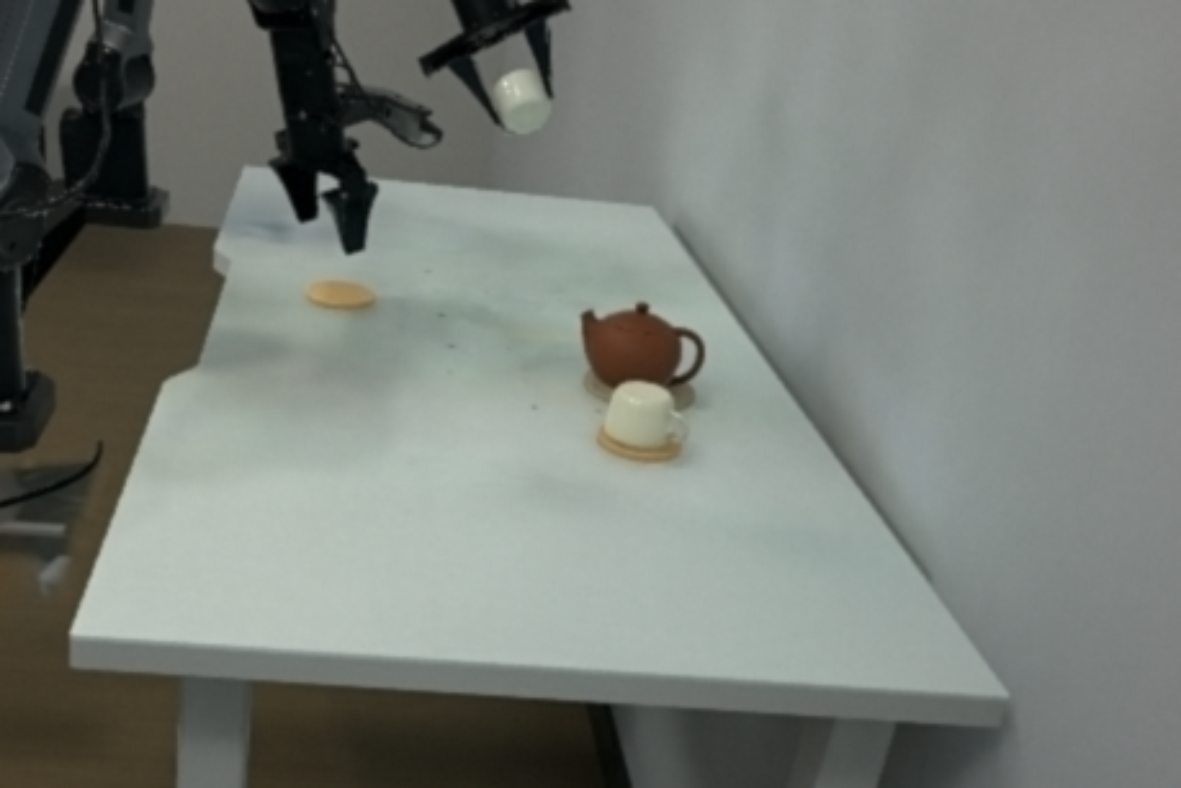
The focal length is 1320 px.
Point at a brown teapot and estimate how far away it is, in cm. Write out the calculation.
Pixel: (608, 346)
Edge pixels: (584, 345), (701, 368)
Apparent size = sqrt((701 - 584)**2 + (368 - 345)**2) = 119 px
Actual size ~ 11.0 cm
Distance = focal length * actual size / apparent size = 1320 * 11.0 / 119 = 122.0 cm
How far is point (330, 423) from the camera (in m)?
1.097
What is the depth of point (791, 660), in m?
0.847
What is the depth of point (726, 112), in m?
1.598
